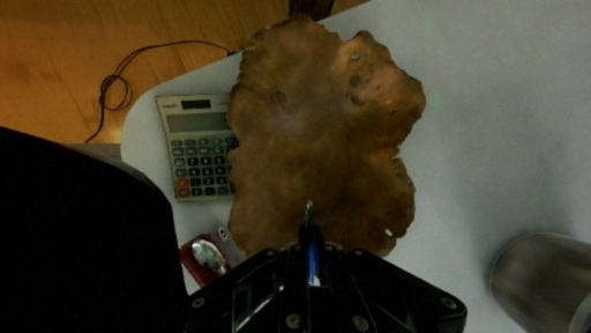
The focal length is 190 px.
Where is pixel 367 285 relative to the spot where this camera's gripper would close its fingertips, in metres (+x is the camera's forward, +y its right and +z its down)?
(-0.049, 0.036, 0.016)

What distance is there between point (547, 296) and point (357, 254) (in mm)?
312

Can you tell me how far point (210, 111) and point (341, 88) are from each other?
6.58 inches

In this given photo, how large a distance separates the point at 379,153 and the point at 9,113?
1.686 metres

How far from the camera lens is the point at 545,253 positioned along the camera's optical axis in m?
0.258

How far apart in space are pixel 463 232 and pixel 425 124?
182mm

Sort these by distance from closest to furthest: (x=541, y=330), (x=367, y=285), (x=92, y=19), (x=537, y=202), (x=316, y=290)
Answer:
(x=316, y=290) < (x=367, y=285) < (x=541, y=330) < (x=537, y=202) < (x=92, y=19)

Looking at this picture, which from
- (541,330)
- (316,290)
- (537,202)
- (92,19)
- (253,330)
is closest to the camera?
(253,330)

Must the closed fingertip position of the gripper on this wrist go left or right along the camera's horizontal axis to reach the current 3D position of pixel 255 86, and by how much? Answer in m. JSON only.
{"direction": "left", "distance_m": 0.058}

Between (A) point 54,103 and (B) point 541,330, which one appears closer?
(B) point 541,330

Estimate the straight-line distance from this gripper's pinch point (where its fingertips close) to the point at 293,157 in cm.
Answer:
11.9

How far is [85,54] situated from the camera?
91.7 centimetres

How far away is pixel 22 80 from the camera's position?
0.921 meters

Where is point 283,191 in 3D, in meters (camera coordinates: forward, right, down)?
(0.267, -0.017, 0.035)

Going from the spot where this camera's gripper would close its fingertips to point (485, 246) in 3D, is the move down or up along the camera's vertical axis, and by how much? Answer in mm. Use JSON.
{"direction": "down", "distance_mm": 65}

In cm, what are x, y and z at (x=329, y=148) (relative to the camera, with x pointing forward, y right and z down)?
(26.7, 4.8, -2.5)

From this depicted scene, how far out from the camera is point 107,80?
3.014 ft

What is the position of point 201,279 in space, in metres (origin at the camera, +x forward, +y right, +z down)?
(0.252, -0.125, 0.150)

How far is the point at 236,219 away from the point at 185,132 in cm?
13.2

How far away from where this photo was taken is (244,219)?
0.795 feet

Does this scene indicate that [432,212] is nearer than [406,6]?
No

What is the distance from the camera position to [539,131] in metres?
0.282

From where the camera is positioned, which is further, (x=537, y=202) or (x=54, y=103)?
(x=54, y=103)

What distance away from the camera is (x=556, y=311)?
0.734ft

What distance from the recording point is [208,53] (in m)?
0.935

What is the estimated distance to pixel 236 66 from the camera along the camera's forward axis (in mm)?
257

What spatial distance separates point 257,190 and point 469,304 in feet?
1.291
